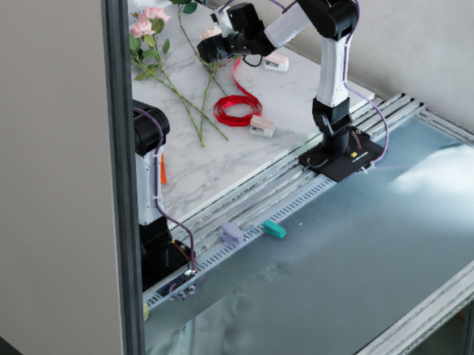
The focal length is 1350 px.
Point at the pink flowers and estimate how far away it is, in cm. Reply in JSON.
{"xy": [151, 17], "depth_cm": 370.1}
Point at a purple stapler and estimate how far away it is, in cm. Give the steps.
Pixel: (229, 234)
Endpoints: (222, 229), (243, 239)
Span in pixels = √((243 − 222)² + (239 − 229)²) = 23 px
Actual span ≈ 5.3 cm
Depth = focal length × actual span / span in pixels = 1350 × 5.3 / 23 = 311.1 cm
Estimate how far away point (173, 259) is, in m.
2.99
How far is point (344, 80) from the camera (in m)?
3.19
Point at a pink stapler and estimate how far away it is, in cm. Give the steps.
Pixel: (260, 128)
Endpoints: (250, 123), (274, 128)
Span in pixels = √((274 − 250)² + (128 − 123)²) = 25 px
Actual span ≈ 6.1 cm
Depth = focal length × actual span / span in pixels = 1350 × 6.1 / 25 = 329.4 cm
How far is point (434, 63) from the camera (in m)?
3.40
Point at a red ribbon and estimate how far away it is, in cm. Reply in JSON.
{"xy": [239, 123], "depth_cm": 339.8}
